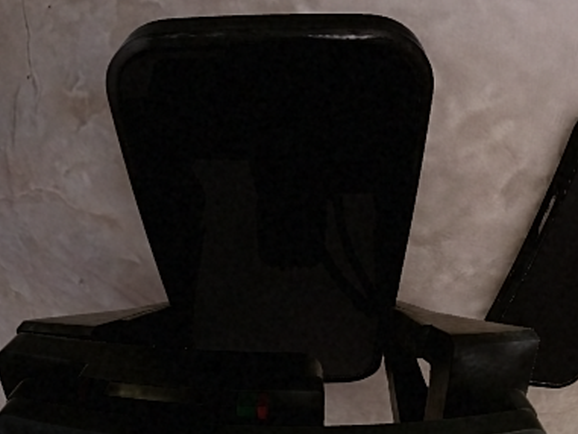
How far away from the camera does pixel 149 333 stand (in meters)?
0.137

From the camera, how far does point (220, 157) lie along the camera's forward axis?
119 mm

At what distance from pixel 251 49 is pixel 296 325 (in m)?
0.103

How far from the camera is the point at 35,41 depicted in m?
0.198

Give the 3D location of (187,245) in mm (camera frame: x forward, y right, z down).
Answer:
(142, -30, 9)

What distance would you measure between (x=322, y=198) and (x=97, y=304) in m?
0.187

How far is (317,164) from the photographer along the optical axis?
120 millimetres

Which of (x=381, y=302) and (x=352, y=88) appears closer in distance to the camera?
(x=352, y=88)

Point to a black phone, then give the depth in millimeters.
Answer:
(229, 137), 115 millimeters

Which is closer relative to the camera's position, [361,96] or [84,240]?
[361,96]

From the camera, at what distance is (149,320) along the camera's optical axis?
5.44 inches

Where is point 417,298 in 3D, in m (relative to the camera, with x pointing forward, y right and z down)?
(0.236, 0.064, 0.041)

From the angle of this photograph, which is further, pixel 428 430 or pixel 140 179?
pixel 140 179

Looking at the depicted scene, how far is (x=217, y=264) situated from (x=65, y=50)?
0.131 metres

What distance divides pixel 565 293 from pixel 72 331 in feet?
0.704

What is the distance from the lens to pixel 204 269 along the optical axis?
14.9 cm

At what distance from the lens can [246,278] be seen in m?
0.152

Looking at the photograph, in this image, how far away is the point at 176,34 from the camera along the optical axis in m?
0.096
